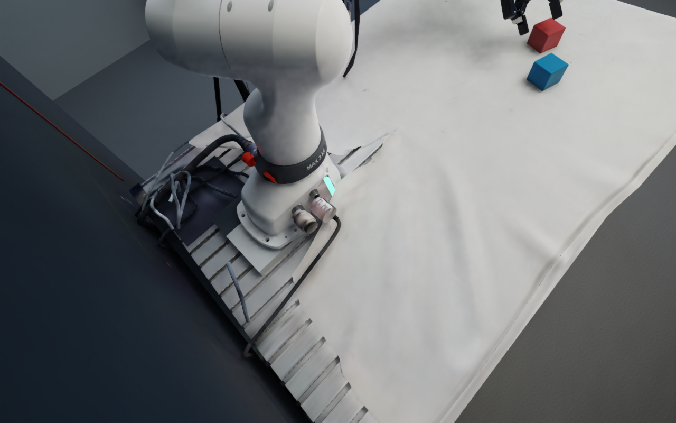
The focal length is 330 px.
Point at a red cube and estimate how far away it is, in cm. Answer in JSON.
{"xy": [541, 37], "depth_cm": 78.9}
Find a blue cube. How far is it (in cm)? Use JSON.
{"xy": [549, 69], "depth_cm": 71.9}
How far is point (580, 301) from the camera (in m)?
1.224
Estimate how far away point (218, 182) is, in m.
0.756
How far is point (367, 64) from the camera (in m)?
0.879
